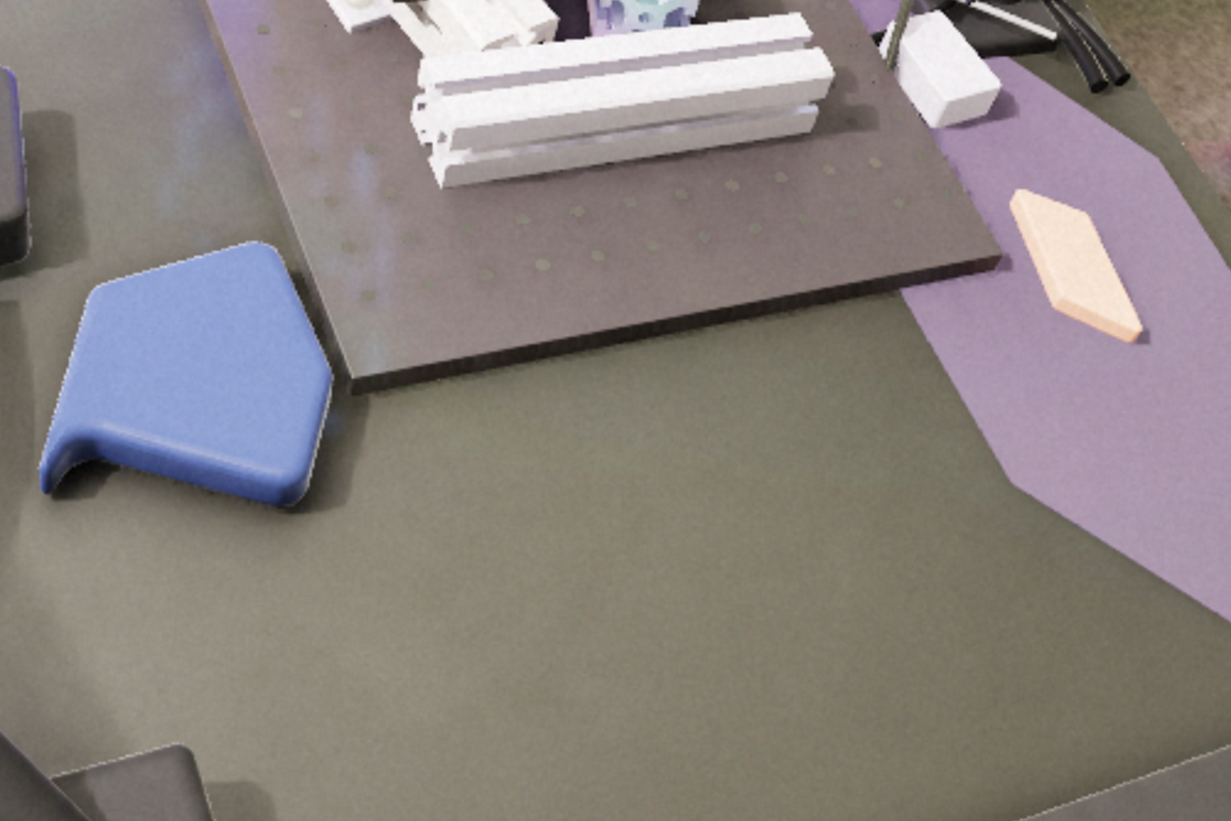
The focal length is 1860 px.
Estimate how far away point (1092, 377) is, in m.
0.83
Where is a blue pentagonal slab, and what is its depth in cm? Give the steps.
Location: (205, 389)
Endpoints: (69, 363), (333, 377)
Apparent size = √((333 − 69)² + (377 − 363)²) = 264 px
Real size ≈ 9.4 cm
Depth = focal length × real size / apparent size = 1860 × 9.4 / 264 = 66.2 cm
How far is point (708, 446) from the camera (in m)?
0.75
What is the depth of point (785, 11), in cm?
90.3
